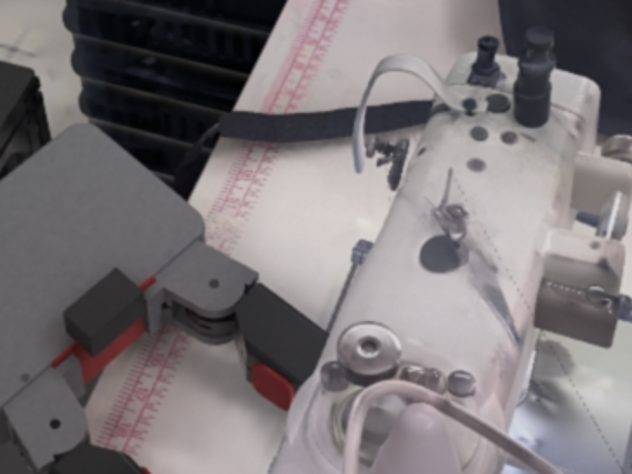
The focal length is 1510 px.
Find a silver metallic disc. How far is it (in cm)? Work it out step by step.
Location: (372, 353)
Endpoints: (337, 354), (400, 354)
Size in the image = 400 − 337 = 63 px
Actual size ≈ 2.5 cm
Depth = focal length × actual size ÷ size in the image = 1510 × 2.5 ÷ 63 = 59.9 cm
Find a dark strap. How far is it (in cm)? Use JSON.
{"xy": [344, 118], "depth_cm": 101.0}
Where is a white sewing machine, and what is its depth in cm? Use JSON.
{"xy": [514, 160], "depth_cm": 70.1}
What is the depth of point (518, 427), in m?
0.847
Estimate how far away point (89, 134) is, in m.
0.919
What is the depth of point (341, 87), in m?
1.041
